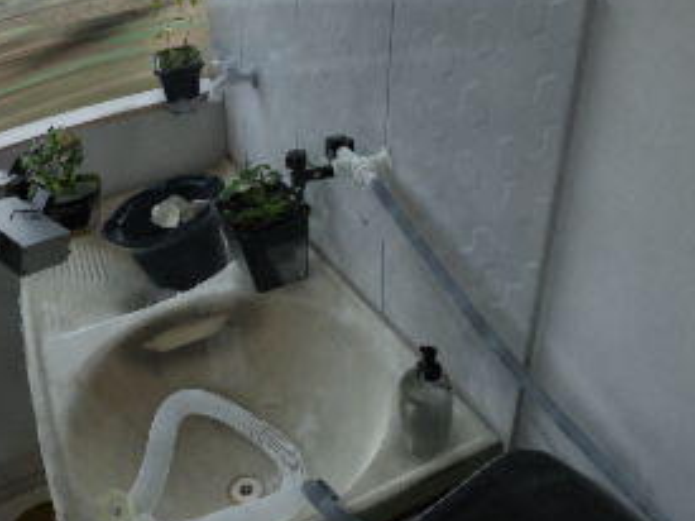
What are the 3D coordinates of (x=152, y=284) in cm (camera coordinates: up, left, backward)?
(-4.1, 42.2, -132.7)

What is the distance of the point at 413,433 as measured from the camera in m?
0.743

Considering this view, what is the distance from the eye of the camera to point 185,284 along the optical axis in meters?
1.296

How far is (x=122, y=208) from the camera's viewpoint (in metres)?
1.355

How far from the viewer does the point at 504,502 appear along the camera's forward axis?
492 millimetres

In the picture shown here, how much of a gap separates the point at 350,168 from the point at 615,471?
0.497 meters

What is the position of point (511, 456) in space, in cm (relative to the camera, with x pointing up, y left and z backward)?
(-17.5, -14.4, -52.8)

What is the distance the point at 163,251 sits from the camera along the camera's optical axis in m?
1.240

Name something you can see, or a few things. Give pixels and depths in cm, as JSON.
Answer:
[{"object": "grey hose", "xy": [600, 459], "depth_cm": 54.1}, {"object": "black rectangular planter", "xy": [183, 77], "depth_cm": 138.5}, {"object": "green flower pot", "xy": [77, 196], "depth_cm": 94.6}, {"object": "soap bottle", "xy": [430, 400], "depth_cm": 71.4}, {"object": "white flexible drain hose", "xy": [183, 403], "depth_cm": 99.4}, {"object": "black square plant pot", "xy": [281, 249], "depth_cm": 106.4}]

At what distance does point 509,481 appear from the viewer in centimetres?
50.4

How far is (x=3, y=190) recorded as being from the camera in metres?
0.897

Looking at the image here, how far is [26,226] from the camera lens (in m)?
0.793
